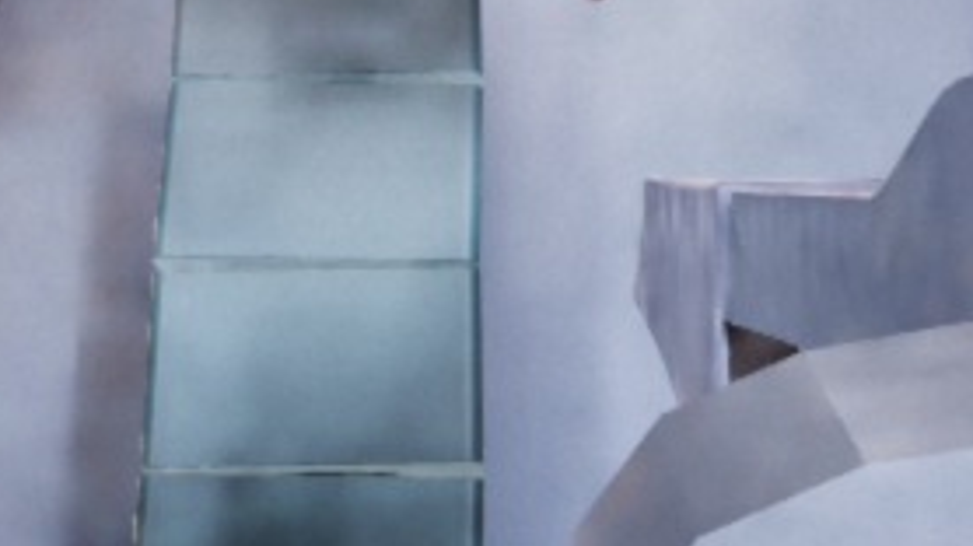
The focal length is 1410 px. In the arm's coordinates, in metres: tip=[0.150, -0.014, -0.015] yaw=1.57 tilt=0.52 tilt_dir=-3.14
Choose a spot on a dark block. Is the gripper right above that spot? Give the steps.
Dark block: at (428, 5)
Where the gripper would land: (327, 307)
Gap right in the picture ≈ 0.011 m
Gap up in the picture ≈ 0.036 m
Picture right, in the arm's axes = (cos(yaw), sin(yaw)) = (cos(1.57), sin(1.57)) = (0.001, 1.000)
Picture up, in the arm's axes = (-sin(yaw), cos(yaw)) = (-1.000, 0.001)
Move = gap right × picture right + gap up × picture up = 0.011 × (0.001, 1.000) + 0.036 × (-1.000, 0.001) = (-0.036, 0.011) m
New position = tip + move = (0.150, -0.014) + (-0.036, 0.011) = (0.114, -0.003) m
Length of the move = √((-0.036)² + 0.011²) = 0.038 m
Lined up (within 0.02 m)? 0.038 ≥ 0.02, so no
